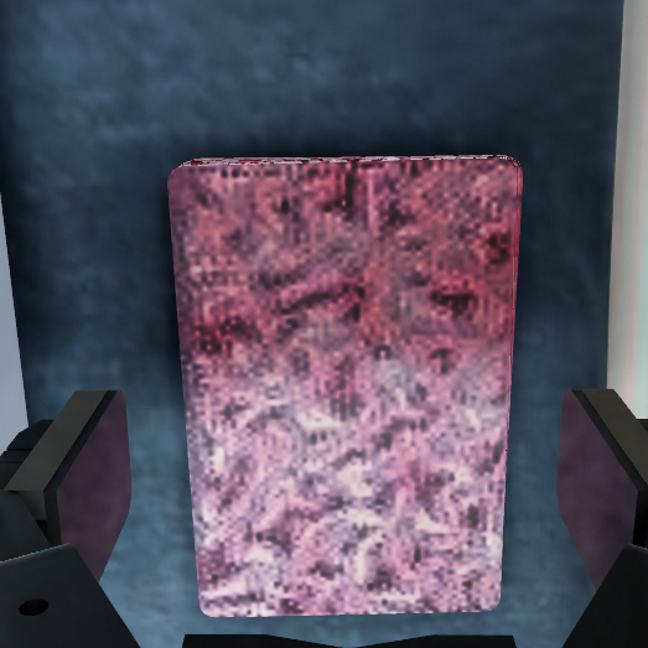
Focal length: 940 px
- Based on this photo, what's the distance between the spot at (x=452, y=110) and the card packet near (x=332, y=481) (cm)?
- 7.0 cm.
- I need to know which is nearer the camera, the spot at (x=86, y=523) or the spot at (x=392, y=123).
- The spot at (x=86, y=523).
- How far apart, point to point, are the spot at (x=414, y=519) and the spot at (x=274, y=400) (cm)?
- 3.5 cm.
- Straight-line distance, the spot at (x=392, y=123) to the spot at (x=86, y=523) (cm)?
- 8.2 cm.
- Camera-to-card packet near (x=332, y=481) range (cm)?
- 17.5 cm.
